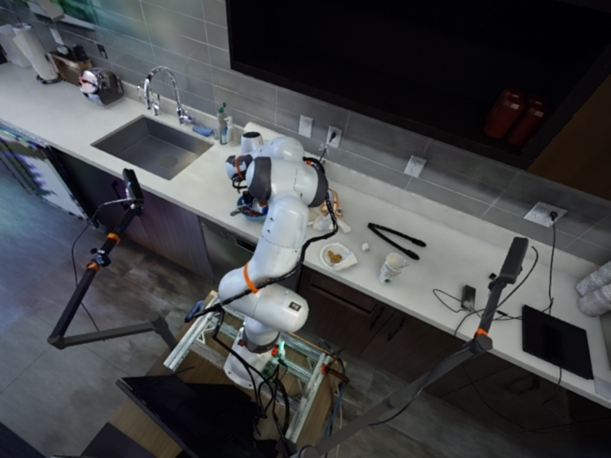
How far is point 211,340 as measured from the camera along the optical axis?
3.668 ft

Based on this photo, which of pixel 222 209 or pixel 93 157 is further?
pixel 93 157

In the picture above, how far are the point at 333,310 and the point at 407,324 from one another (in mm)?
394

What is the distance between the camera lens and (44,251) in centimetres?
220.9

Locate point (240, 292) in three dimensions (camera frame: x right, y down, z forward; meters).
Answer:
(-0.166, 0.162, 0.769)

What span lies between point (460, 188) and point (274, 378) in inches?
47.39

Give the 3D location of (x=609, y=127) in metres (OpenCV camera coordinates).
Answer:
(0.816, -0.272, 0.804)

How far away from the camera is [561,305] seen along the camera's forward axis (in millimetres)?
1383

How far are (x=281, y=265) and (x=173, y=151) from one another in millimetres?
1647

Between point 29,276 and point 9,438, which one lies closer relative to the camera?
point 9,438

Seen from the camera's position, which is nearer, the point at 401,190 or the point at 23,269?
the point at 401,190

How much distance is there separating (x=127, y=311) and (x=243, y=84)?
5.334 feet

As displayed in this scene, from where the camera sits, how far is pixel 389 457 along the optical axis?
165.9 centimetres

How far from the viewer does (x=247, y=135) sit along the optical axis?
1.120 meters

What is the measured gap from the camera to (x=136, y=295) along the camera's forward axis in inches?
81.83

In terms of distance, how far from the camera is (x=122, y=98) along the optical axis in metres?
2.044

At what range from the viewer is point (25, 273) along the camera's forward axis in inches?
82.29

